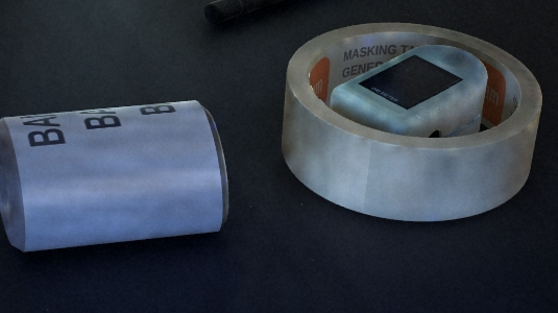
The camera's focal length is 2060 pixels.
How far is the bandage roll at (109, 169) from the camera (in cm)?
70.7
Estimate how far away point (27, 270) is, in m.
0.703
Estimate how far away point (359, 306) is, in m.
0.694
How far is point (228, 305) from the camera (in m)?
0.691
